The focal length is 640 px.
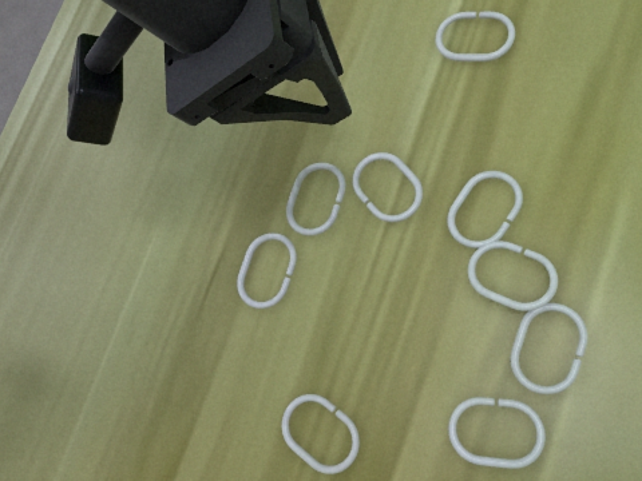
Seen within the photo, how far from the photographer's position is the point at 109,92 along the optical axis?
316 millimetres

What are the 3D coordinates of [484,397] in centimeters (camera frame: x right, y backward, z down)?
(9.9, -38.8, 9.5)

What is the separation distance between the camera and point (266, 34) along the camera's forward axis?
0.262 m

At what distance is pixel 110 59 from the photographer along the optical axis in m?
0.311

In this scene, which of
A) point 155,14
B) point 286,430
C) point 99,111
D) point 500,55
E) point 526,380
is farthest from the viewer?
point 500,55

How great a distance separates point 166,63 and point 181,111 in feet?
0.108

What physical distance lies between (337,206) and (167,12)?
0.212 meters

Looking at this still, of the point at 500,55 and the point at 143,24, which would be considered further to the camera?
the point at 500,55

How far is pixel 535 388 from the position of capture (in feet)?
1.243

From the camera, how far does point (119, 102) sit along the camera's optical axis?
31.9 cm

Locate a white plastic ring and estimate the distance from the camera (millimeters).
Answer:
(472, 265), 409 millimeters

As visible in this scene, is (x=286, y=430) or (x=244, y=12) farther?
(x=286, y=430)

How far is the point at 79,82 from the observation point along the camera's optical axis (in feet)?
1.024

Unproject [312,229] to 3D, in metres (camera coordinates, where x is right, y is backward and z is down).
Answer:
(-0.006, -0.451, -0.008)

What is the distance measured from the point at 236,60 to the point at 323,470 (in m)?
0.260

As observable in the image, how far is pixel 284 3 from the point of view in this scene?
0.277 meters

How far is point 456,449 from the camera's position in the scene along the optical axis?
383 millimetres

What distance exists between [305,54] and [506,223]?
0.190m
